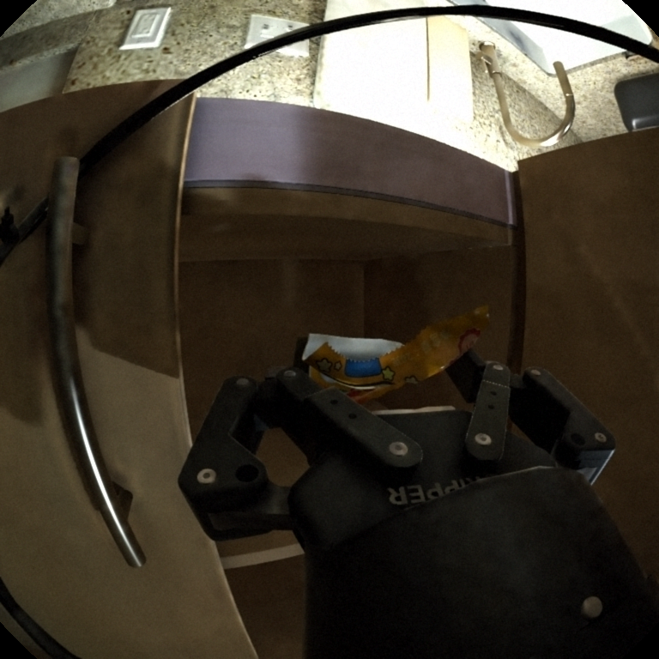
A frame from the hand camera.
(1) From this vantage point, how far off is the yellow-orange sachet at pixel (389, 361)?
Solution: 13.0 centimetres
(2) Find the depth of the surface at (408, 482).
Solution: 7.2 centimetres
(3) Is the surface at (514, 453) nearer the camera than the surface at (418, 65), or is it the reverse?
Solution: the surface at (514, 453)
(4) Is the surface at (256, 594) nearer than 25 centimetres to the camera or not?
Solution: no
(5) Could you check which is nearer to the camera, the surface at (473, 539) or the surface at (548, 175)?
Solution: the surface at (473, 539)
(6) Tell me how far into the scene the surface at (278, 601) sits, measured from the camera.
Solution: 36.9 centimetres
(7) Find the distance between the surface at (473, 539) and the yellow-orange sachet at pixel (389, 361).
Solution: 9.9 centimetres
